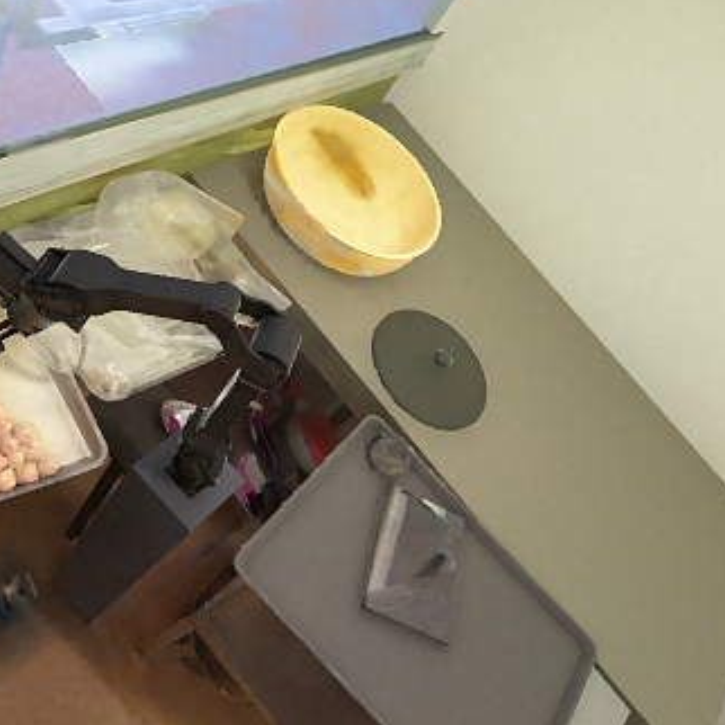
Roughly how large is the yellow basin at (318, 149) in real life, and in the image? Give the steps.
True size: about 39.1 cm
Edges: (279, 123), (414, 258)
Size in pixels = sqrt((414 - 279)^2 + (258 - 123)^2) = 191 px
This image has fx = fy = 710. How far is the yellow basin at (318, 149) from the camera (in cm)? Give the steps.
Distance from the camera = focal length * true size / size in pixels = 710 * 39.1 / 191 = 145.3 cm
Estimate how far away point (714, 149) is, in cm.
142.7
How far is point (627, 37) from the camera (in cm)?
143.5
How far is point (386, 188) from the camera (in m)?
1.63
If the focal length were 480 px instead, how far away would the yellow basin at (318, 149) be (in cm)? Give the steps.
Distance from the camera = focal length * true size / size in pixels = 480 * 39.1 / 191 = 98.3 cm
